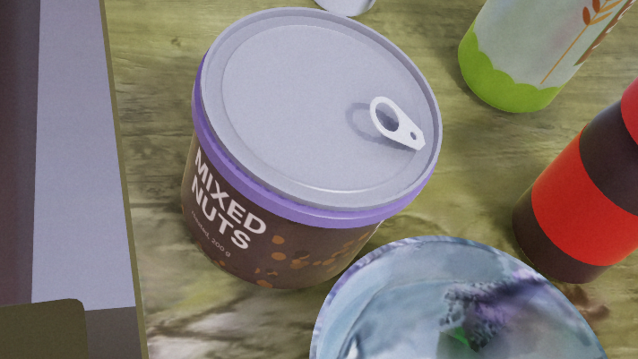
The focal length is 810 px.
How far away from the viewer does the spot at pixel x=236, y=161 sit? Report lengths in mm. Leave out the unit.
292
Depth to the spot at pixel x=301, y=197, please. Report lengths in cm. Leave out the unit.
29.0
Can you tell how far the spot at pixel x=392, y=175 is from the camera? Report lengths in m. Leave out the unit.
0.312
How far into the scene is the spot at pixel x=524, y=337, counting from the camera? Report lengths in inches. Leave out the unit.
13.4
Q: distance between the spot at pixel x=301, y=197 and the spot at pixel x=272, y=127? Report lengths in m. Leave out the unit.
0.033
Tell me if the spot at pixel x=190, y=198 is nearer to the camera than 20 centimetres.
No
